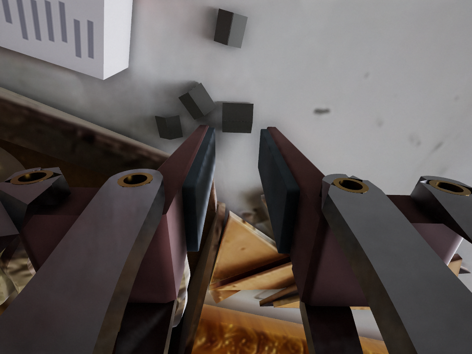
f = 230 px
**How far does the hand need to go straight ahead to be even with the wooden triangle at <240, 257>?**
approximately 0.6 inches

**How far does the hand need to go straight ahead to be even with the spot at <251, 269>?**
approximately 0.7 inches

**How far does the hand need to go straight ahead to be even with the spot at <97, 126>?**
approximately 0.2 inches

**How far does the hand need to go straight ahead to be even with the spot at <233, 317>?**
approximately 1.0 inches

**How much should the claw move across and up or down to aim at the wooden triangle at <240, 257>?**
right by 0.1 inches, down by 3.3 inches

